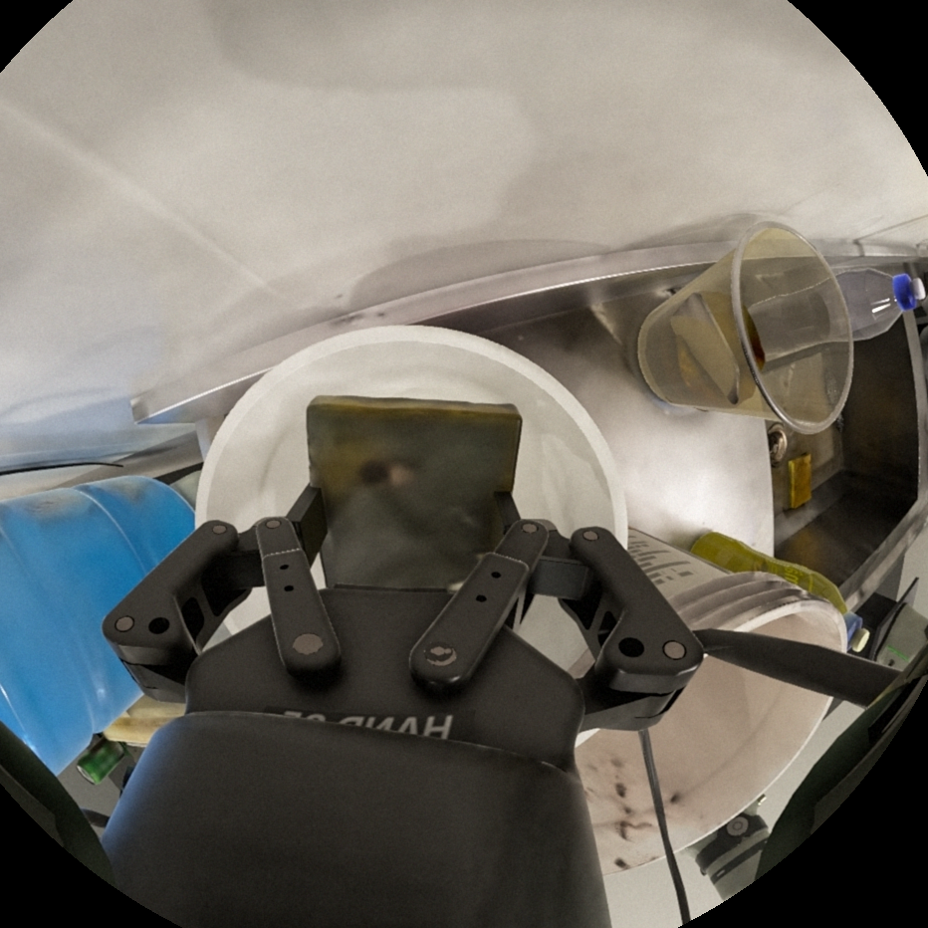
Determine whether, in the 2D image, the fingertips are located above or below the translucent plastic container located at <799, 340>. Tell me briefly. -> The fingertips appear below the translucent plastic container located at <799, 340> in the 2D image.
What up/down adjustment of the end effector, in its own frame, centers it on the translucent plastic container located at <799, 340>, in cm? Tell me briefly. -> Move the gripper 8.3 centimetres up.
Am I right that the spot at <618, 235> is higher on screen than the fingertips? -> Yes.
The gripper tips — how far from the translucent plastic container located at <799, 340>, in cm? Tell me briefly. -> I'd put it at 33.0 centimetres.
